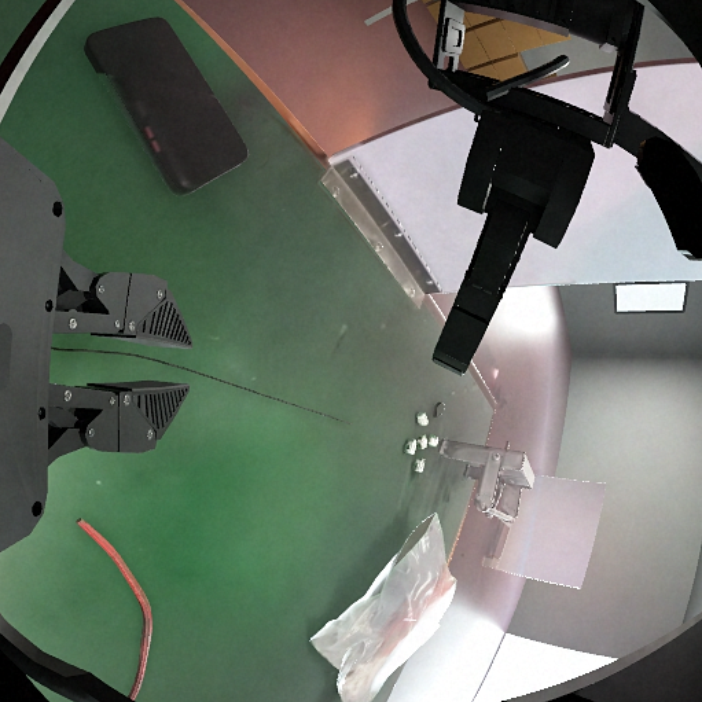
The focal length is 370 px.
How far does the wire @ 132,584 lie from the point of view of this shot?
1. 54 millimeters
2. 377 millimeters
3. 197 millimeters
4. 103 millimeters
3
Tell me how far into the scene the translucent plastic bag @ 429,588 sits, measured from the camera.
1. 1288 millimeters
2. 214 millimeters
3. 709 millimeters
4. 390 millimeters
4
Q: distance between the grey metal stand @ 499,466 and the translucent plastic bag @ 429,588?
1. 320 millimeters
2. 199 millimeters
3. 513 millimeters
2
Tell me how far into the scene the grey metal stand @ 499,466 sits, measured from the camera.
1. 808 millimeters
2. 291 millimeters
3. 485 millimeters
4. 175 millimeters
3
